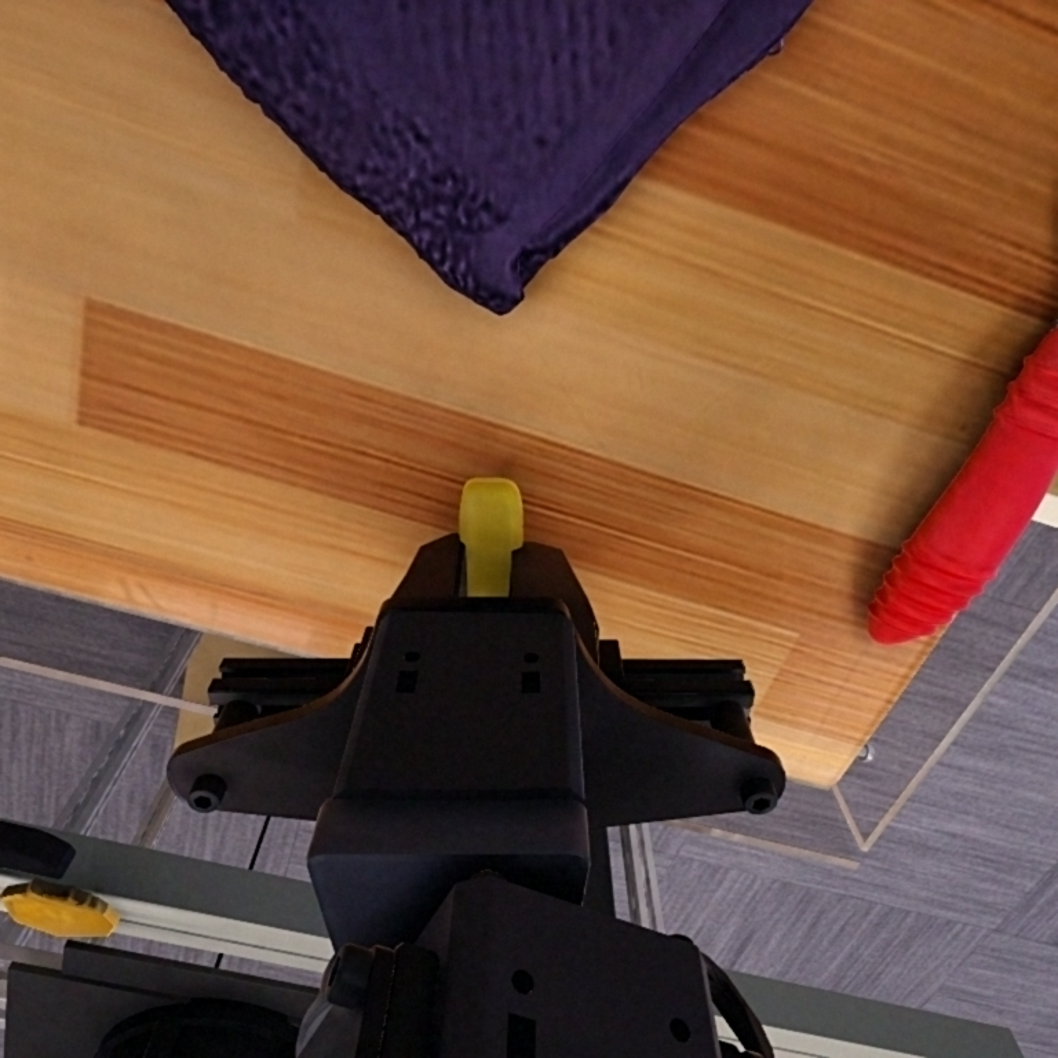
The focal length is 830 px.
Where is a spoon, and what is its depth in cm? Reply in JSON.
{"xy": [966, 517], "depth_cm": 18.7}
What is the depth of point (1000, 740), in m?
1.035
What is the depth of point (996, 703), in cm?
100.7
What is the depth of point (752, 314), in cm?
18.0
